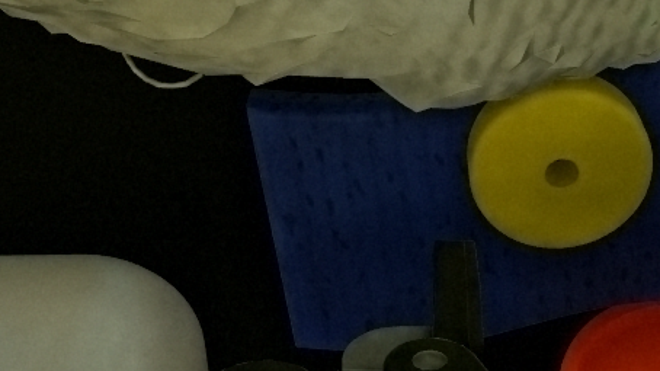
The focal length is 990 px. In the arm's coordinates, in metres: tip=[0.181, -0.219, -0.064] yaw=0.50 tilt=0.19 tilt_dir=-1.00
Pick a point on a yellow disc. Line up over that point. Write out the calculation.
Yellow disc: pixel (510, 201)
Where the gripper would land: (588, 192)
Gap right in the picture ≈ -0.016 m
Gap up in the picture ≈ -0.002 m
Picture right, in the arm's axes = (cos(yaw), sin(yaw)) = (cos(0.50), sin(0.50)) = (0.878, 0.479)
Picture up, in the arm's axes = (-sin(yaw), cos(yaw)) = (-0.479, 0.878)
Move = gap right × picture right + gap up × picture up = -0.016 × (0.878, 0.479) + (-0.002) × (-0.479, 0.878) = (-0.013, -0.009) m
Target = tip + move = (0.181, -0.219) + (-0.013, -0.009) = (0.168, -0.228) m
Distance to move = √((-0.013)² + (-0.009)²) = 0.016 m
Lined up before moving (within 0.02 m)? 0.016 < 0.02, so yes
